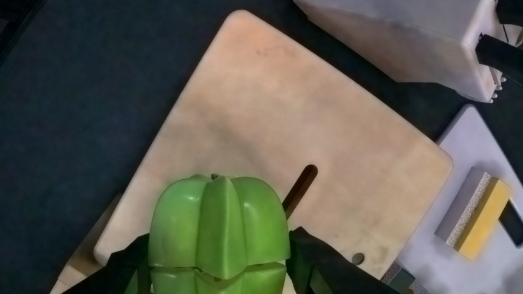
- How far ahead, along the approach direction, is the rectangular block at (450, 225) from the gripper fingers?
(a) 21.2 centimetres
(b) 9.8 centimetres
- (b) 9.8 centimetres
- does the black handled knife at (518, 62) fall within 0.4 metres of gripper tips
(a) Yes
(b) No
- (a) Yes
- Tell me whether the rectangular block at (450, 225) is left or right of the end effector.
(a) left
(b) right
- (b) right
